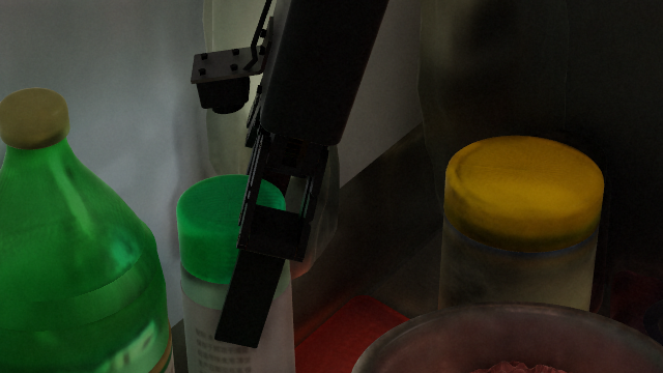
The straight-line distance between the surface at (461, 271) and the surface at (109, 263) is 29 centimeters.
The surface at (370, 311) and the surface at (652, 296) are 19 centimeters apart.
The z-distance from the camera to the surface at (370, 311) is 117 centimeters.
